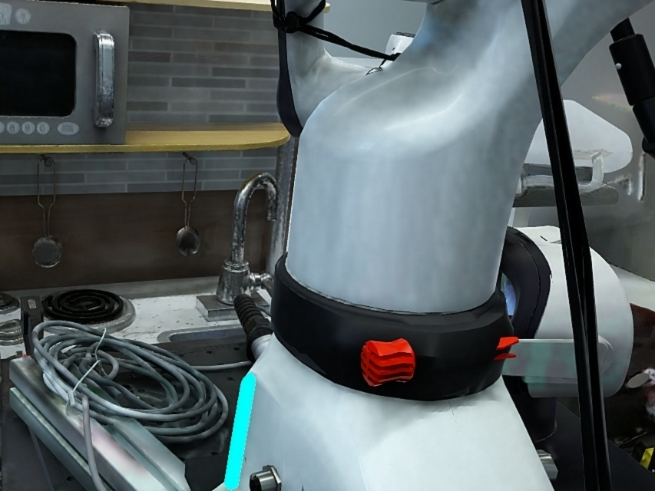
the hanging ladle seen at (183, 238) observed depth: 127cm.
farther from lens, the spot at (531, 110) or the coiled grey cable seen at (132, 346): The coiled grey cable seen at (132, 346).
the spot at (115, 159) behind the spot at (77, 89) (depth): 18cm.
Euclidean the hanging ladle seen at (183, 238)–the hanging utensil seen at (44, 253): 19cm.
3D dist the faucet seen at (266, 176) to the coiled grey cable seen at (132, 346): 57cm.
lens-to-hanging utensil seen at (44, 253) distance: 118cm.
